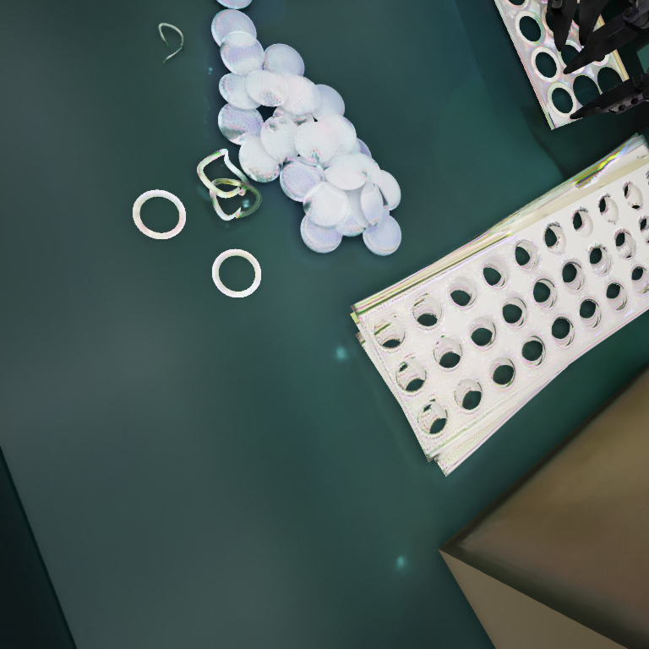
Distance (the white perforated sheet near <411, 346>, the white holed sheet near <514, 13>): 32.1 cm
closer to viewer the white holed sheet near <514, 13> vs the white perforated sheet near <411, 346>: the white perforated sheet
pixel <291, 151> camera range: 36.2 cm
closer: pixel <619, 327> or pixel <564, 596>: pixel <564, 596>
